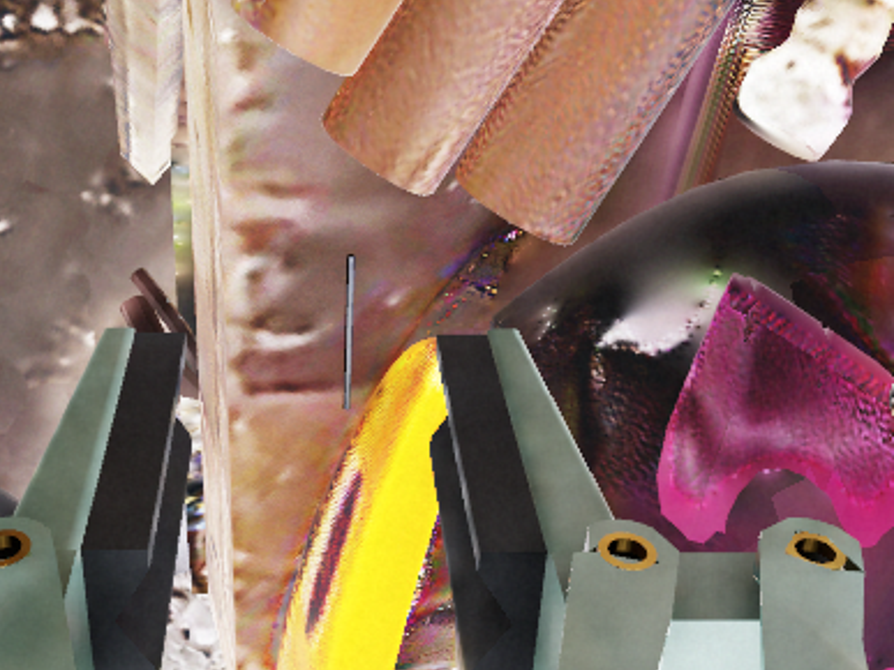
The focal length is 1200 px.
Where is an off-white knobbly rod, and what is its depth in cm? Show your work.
Location: (805, 98)
Edges: (797, 15), (868, 69)
Apparent size = √((868 - 797)² + (69 - 15)²) = 89 px
Real size ≈ 1.7 cm
Depth = focal length · real size / apparent size = 1200 · 1.7 / 89 = 22.9 cm
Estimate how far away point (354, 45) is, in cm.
19.3
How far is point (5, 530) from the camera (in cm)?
12.7
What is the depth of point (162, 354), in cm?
17.1
